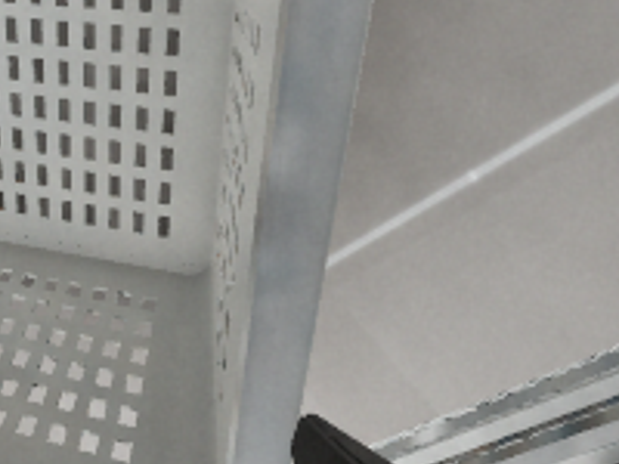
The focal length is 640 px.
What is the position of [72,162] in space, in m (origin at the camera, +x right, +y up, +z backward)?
(-0.094, 0.028, -0.240)

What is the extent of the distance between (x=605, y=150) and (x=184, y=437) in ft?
0.528

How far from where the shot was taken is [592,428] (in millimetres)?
309

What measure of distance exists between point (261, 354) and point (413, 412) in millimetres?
160

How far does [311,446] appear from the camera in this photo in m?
0.113

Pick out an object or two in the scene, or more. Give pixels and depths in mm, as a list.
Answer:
- white plastic basket [267, 153]: 125 mm

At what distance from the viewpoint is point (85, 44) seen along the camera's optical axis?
0.726 ft

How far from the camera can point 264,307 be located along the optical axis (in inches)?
5.44

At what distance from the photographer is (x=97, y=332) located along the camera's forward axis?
9.09 inches

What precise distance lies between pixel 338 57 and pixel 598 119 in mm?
142

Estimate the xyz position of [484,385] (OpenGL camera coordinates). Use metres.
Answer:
(0.061, -0.058, -0.280)

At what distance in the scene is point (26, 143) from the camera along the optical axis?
23.7 centimetres

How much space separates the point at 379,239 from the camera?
25.5cm

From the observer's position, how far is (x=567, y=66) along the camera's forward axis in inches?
8.88
